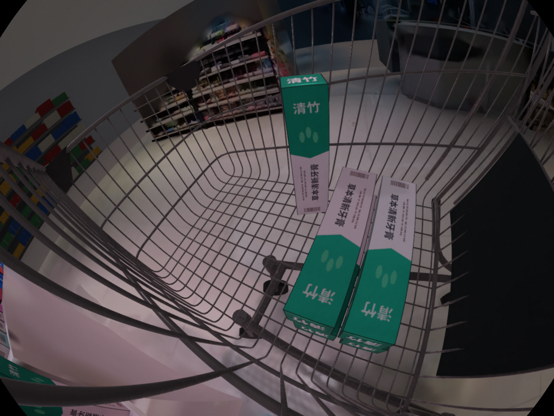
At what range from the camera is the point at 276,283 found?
25.67 inches

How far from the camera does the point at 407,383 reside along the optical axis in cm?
18.3

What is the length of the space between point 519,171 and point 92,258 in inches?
15.00

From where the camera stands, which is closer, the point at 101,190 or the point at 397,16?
the point at 397,16

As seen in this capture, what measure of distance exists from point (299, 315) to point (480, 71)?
370mm

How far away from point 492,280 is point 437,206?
0.22 meters

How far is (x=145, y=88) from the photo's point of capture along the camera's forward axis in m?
0.29

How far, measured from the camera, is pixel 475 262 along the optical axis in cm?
19.1

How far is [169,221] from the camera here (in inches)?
14.63

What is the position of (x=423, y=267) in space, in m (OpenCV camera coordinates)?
(0.223, 0.090, 0.281)

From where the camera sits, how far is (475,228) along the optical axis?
214 mm

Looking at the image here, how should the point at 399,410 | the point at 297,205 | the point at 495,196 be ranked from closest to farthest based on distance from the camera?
the point at 399,410
the point at 495,196
the point at 297,205

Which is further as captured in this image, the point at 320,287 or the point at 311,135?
the point at 311,135

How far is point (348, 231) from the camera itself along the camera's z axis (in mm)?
247

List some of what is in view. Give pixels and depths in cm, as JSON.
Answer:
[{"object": "grey metal shopping cart", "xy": [510, 214], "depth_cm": 15.3}, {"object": "box", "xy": [317, 305], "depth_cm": 19.8}]

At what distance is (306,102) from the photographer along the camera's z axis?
233mm

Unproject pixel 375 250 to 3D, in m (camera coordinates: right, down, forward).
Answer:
(0.107, 0.046, 0.226)

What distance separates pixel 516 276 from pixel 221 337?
0.30m
